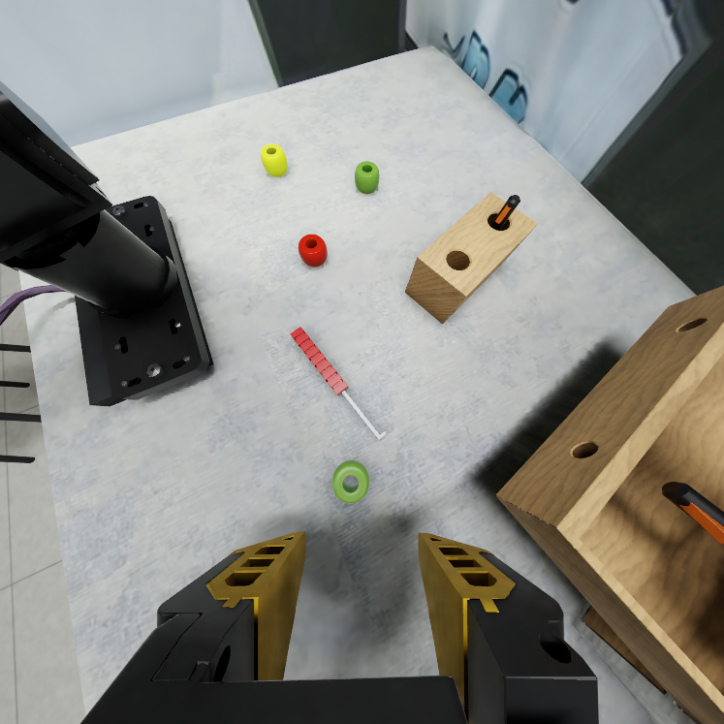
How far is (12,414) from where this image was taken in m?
0.649

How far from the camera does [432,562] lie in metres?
0.093

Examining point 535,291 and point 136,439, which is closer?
point 136,439

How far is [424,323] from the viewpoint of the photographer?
0.215m

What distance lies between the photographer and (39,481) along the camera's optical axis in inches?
32.95

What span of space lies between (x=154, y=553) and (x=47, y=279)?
20.1cm

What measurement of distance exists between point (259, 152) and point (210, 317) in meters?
0.227

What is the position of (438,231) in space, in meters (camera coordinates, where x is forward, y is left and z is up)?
(0.244, -0.086, 0.148)

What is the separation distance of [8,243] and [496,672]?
0.251 metres

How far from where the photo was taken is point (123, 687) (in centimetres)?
4.3

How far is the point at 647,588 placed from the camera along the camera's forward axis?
11.6 centimetres

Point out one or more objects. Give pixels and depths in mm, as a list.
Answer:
- hook (309, 347): 194 mm
- pin (705, 515): 81 mm
- green bead (342, 470): 161 mm
- wooden block (447, 290): 176 mm
- red bead (313, 252): 211 mm
- yellow bead (275, 164): 248 mm

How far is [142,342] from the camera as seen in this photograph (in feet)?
0.598

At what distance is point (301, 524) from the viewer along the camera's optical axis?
0.555ft

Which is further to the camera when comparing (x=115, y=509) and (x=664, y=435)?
(x=115, y=509)

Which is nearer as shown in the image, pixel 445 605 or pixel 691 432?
pixel 445 605

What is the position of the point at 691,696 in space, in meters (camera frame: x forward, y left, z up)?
(0.088, -0.132, -0.133)

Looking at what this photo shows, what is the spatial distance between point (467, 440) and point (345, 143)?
376 millimetres
